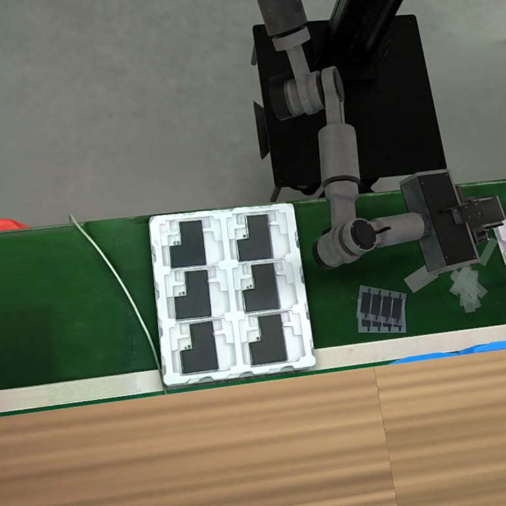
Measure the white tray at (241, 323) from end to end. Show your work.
Physical size ~ 32.0 cm
Edge pixels: (219, 210), (240, 377)
Apparent size = sqrt((240 - 219)**2 + (377 - 210)**2) = 168 px
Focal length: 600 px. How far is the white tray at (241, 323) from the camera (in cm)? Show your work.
Distance from the camera = focal length * physical size / apparent size = 600 * 32.0 / 168 = 114.3 cm
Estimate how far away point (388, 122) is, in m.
1.72
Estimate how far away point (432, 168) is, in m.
1.71
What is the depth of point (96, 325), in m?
1.13
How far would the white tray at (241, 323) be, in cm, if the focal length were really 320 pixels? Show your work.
Distance from the camera = focal length * physical size / apparent size = 320 * 32.0 / 168 = 61.0 cm
